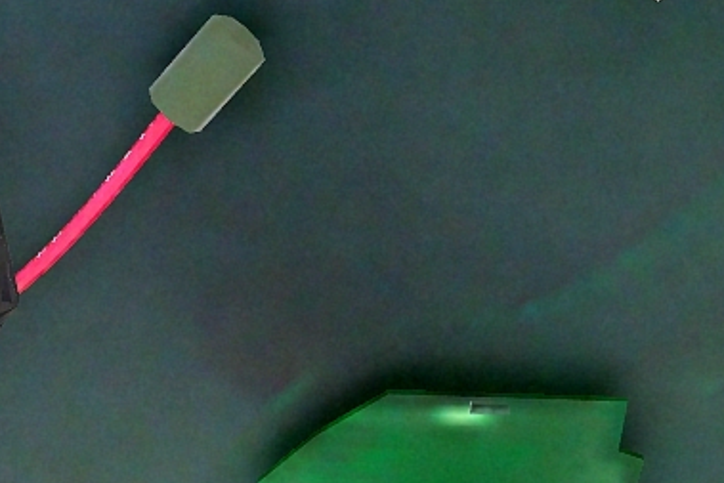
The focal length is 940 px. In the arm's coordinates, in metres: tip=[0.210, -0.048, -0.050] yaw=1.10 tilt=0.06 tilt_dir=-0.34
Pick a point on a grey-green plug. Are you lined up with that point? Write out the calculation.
Grey-green plug: pixel (212, 83)
Going straight down, the gripper lands at: (408, 61)
Offset right in the image ≈ -0.024 m
Offset up in the image ≈ 0.000 m
Image right, in the arm's axes = (cos(yaw), sin(yaw)) = (cos(1.10), sin(1.10)) = (0.454, 0.891)
Image up, in the arm's axes = (-sin(yaw), cos(yaw)) = (-0.891, 0.454)
Move = offset right * image right + offset up * image up = -0.024 * (0.454, 0.891) + 0.000 * (-0.891, 0.454) = (-0.011, -0.021) m
New position = tip + move = (0.210, -0.048) + (-0.011, -0.021) = (0.199, -0.069) m
Length of the move = sqrt((-0.011)^2 + (-0.021)^2) = 0.024 m
Lined up (within 0.02 m)? 0.024 >= 0.02, so no
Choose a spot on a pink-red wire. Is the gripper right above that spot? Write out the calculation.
Pink-red wire: pixel (75, 224)
Going straight down, the gripper lands at: (408, 61)
Offset right in the image ≈ -0.046 m
Offset up in the image ≈ -0.020 m
Image right, in the arm's axes = (cos(yaw), sin(yaw)) = (cos(1.10), sin(1.10)) = (0.454, 0.891)
Image up, in the arm's axes = (-sin(yaw), cos(yaw)) = (-0.891, 0.454)
Move = offset right * image right + offset up * image up = -0.046 * (0.454, 0.891) + (-0.020) * (-0.891, 0.454) = (-0.003, -0.050) m
New position = tip + move = (0.210, -0.048) + (-0.003, -0.050) = (0.207, -0.098) m
Length of the move = sqrt((-0.003)^2 + (-0.050)^2) = 0.050 m
Lined up (within 0.02 m)? 0.050 >= 0.02, so no
